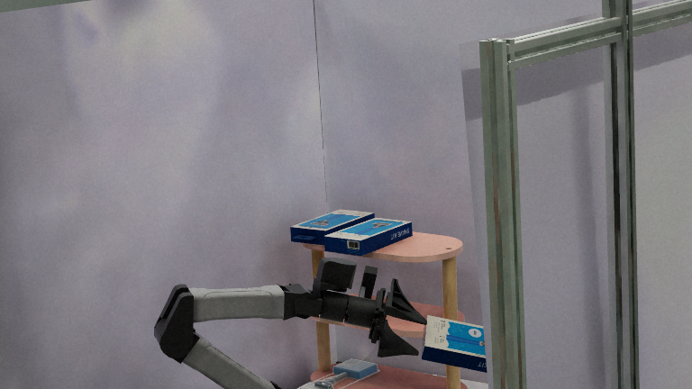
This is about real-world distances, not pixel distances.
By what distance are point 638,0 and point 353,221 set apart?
0.81m

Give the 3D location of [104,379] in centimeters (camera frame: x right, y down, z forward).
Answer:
(-48.1, 37.0, 285.7)

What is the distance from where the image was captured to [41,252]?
2.69 metres

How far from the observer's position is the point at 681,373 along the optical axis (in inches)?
86.10

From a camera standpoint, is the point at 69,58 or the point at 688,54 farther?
the point at 69,58

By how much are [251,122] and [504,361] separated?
62.87 inches

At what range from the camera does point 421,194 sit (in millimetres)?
3287

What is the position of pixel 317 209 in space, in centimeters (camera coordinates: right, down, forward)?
(-6.8, 3.6, 342.3)

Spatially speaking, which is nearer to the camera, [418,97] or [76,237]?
[76,237]

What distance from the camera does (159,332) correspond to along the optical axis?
2.72m

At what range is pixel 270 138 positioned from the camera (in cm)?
324.6

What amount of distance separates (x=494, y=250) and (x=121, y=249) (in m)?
1.37

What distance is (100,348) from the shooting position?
2.84 metres

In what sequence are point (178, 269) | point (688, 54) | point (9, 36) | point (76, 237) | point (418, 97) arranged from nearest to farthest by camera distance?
point (688, 54) < point (9, 36) < point (76, 237) < point (178, 269) < point (418, 97)

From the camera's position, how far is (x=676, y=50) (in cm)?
212.2

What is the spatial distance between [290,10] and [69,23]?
2.305ft

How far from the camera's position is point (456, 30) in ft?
10.28
